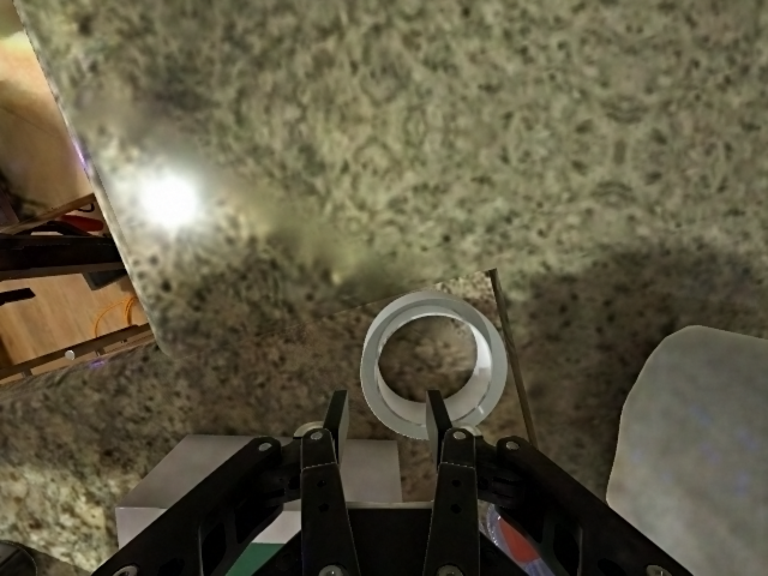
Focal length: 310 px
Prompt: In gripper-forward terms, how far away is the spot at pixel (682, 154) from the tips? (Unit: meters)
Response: For the fingertips to be even with the spot at pixel (682, 154), the arm must advance 0.070m.

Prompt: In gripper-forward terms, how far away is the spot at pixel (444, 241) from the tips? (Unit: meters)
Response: For the fingertips to be even with the spot at pixel (444, 241), the arm must advance 0.067m.

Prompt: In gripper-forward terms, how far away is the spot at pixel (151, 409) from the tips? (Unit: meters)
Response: For the fingertips to be even with the spot at pixel (151, 409), the arm must advance 0.063m.

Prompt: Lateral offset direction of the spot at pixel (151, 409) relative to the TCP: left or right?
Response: To reach the spot at pixel (151, 409), the hand has to go left.

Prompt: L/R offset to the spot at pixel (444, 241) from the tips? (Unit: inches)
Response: Relative to the jaws, the side-to-side position of the spot at pixel (444, 241) is 1.7in right.

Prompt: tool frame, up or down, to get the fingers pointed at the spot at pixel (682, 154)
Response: To aim directly at the spot at pixel (682, 154), the end effector must shift, in its own frame, up.

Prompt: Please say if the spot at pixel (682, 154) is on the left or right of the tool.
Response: To reach the spot at pixel (682, 154), the hand has to go right.

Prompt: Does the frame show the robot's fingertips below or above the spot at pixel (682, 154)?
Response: The robot's fingertips appear below the spot at pixel (682, 154) in the frame.

